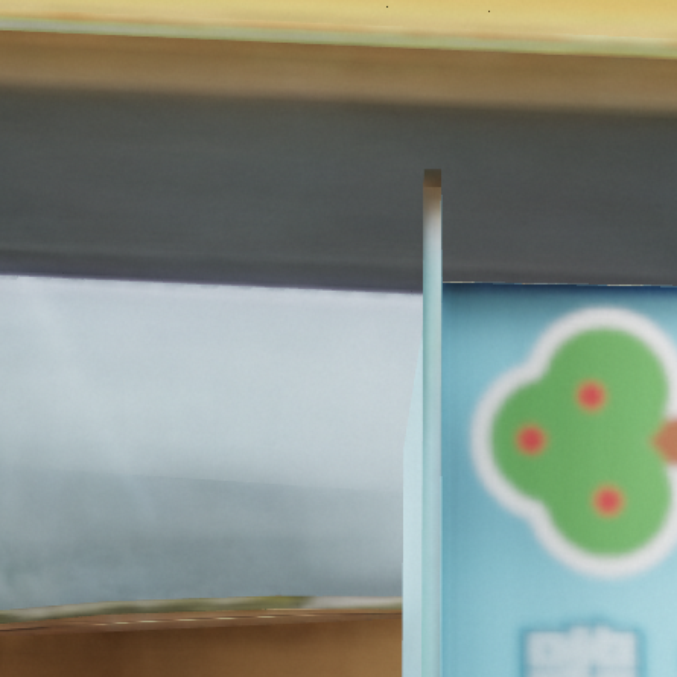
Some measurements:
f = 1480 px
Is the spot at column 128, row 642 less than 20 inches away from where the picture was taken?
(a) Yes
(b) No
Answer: (a)
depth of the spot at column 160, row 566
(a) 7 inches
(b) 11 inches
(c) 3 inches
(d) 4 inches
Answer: (b)
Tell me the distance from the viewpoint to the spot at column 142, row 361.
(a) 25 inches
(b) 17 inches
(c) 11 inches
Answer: (c)
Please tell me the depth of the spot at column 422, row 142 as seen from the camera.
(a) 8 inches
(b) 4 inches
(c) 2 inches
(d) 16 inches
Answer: (a)
